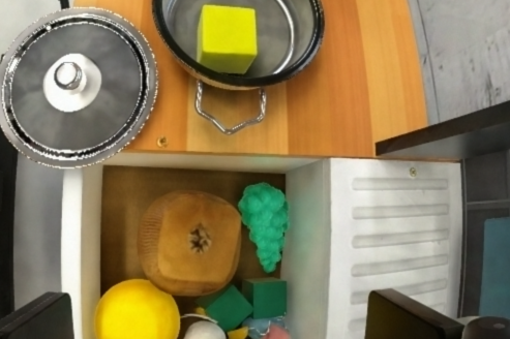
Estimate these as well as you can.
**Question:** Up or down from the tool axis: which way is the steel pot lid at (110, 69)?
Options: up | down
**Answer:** up

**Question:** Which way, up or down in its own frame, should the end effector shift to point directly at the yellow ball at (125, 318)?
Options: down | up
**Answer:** down

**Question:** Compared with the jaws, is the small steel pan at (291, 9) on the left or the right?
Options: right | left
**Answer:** right

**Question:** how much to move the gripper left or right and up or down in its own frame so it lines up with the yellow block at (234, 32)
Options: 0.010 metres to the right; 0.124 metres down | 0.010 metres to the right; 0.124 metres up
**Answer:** 0.010 metres to the right; 0.124 metres up

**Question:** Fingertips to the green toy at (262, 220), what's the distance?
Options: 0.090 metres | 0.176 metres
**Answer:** 0.176 metres

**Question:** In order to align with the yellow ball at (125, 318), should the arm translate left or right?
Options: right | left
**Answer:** left

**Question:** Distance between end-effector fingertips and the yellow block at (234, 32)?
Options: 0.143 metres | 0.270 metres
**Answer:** 0.143 metres

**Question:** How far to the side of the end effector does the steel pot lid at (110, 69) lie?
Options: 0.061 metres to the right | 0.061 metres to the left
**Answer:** 0.061 metres to the left

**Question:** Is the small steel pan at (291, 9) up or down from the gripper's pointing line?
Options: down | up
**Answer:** up

